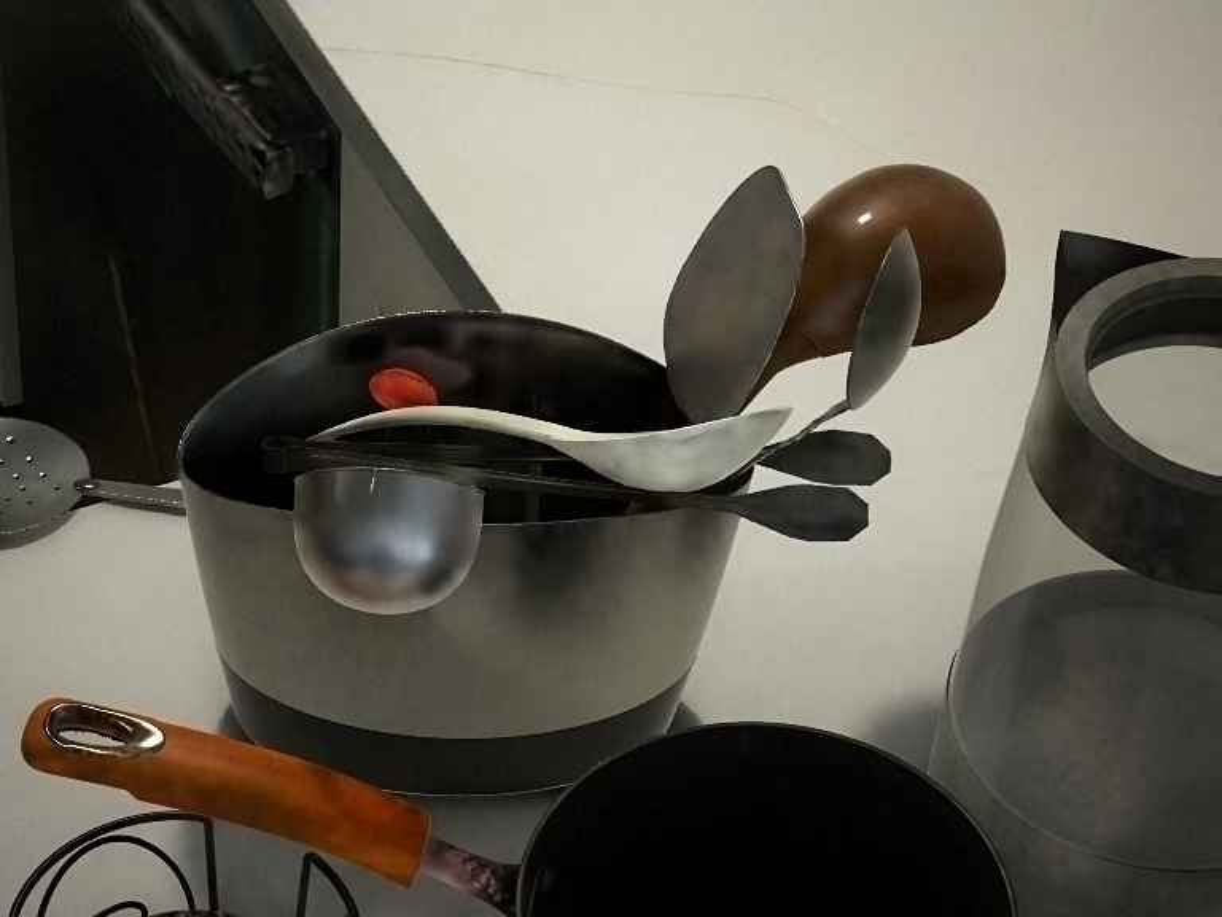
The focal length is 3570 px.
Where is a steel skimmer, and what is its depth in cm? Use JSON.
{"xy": [43, 508], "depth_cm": 147.2}
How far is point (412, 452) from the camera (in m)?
1.331
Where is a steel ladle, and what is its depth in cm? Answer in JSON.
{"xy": [344, 534], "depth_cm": 116.9}
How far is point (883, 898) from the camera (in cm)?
128.6
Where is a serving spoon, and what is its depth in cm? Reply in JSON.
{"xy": [890, 304], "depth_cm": 122.8}
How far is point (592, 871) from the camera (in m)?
1.267
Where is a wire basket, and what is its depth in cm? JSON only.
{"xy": [206, 822], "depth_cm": 124.8}
